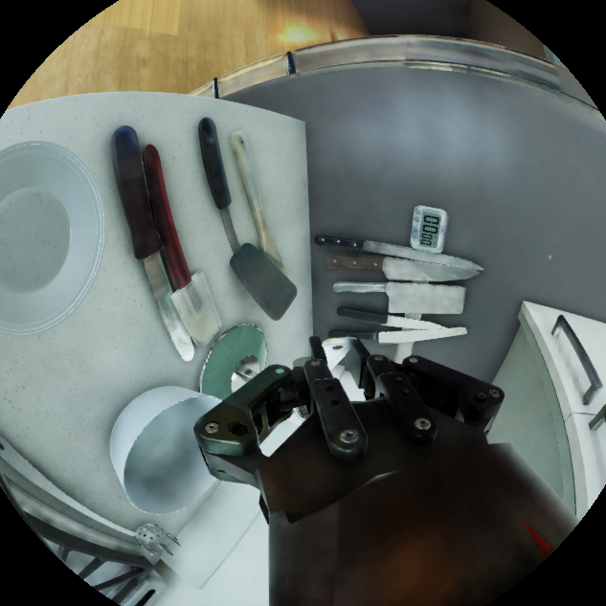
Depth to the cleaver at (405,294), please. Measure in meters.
about 0.486 meters
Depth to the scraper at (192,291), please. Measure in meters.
about 0.267 meters
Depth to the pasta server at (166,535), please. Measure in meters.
about 0.227 meters
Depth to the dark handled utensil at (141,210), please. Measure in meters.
about 0.180 meters
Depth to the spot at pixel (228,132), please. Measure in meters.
about 0.264 meters
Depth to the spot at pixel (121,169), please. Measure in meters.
about 0.149 meters
